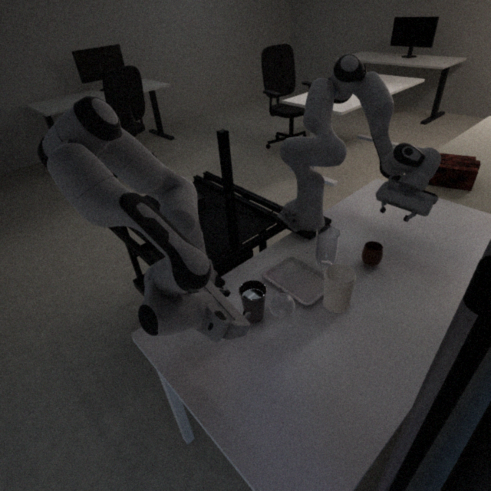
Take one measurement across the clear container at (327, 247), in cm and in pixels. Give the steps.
Physical span ≈ 8.2 cm
Edge pixels: (315, 247), (338, 248)
Apparent span = √((338 - 315)² + (248 - 247)²) = 23 px
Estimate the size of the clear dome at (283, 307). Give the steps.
Physical span ≈ 9.1 cm
Edge pixels: (276, 293), (288, 317)
Apparent span = √((288 - 276)² + (317 - 293)²) = 27 px
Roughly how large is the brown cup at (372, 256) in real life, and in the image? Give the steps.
Physical span ≈ 9.7 cm
Edge pixels: (372, 241), (372, 266)
Apparent span = 266 - 241 = 25 px
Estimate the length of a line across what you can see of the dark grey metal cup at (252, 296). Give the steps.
Physical span ≈ 14.1 cm
Edge pixels: (252, 280), (252, 322)
Apparent span = 322 - 280 = 42 px
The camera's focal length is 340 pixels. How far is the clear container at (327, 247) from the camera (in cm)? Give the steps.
Depth = focal length × physical span / apparent span = 340 × 8.2 / 23 = 121.2 cm
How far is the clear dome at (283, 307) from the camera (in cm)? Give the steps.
Depth = focal length × physical span / apparent span = 340 × 9.1 / 27 = 114.6 cm
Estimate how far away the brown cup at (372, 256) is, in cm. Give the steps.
Depth = focal length × physical span / apparent span = 340 × 9.7 / 25 = 131.9 cm
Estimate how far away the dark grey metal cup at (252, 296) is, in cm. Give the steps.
Depth = focal length × physical span / apparent span = 340 × 14.1 / 42 = 114.1 cm
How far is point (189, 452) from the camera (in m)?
1.513
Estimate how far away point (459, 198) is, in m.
1.661
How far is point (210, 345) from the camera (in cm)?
106.0
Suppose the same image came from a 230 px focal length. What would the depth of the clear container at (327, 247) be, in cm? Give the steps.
Depth = focal length × physical span / apparent span = 230 × 8.2 / 23 = 82.0 cm
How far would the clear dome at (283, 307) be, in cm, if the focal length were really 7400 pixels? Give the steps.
Depth = focal length × physical span / apparent span = 7400 × 9.1 / 27 = 2494.1 cm
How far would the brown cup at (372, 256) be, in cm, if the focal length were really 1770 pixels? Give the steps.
Depth = focal length × physical span / apparent span = 1770 × 9.7 / 25 = 686.8 cm
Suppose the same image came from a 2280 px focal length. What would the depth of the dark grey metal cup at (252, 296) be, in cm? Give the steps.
Depth = focal length × physical span / apparent span = 2280 × 14.1 / 42 = 765.4 cm
